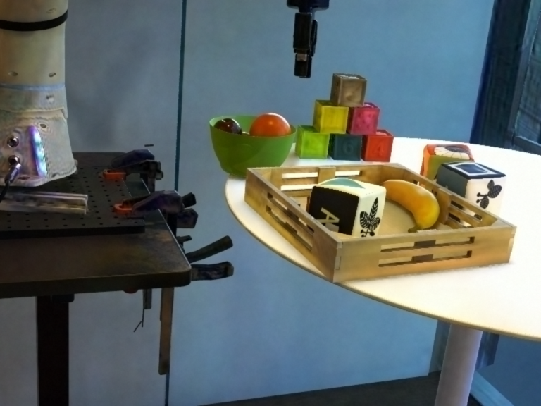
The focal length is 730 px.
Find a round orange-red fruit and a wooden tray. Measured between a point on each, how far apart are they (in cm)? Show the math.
Round orange-red fruit: at (282, 128), depth ≈ 122.2 cm
Wooden tray: at (271, 203), depth ≈ 105.1 cm
Gap across the image ≈ 12.7 cm
Depth gap = 122.2 - 105.1 = 17.1 cm
Total distance = √(gap across the image² + depth gap²) = √(12.7² + 17.1²) = 21.3 cm
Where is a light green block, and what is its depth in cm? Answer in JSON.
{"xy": [304, 149], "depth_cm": 141.1}
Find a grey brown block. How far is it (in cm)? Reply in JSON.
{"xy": [351, 91], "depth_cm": 138.8}
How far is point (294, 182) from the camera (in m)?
1.165
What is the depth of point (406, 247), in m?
0.931
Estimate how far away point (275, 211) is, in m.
1.039
